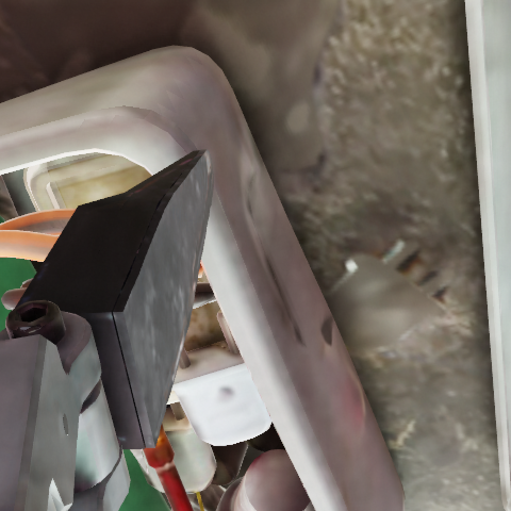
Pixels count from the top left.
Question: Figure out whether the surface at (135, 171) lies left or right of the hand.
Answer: Going by the photo, left.

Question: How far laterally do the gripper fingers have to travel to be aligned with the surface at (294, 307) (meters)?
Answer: 0.019 meters left.

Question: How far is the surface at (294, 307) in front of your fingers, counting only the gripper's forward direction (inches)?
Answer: It's 2.9 inches.

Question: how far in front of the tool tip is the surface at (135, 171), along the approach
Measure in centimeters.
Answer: Roughly 7.9 centimeters.

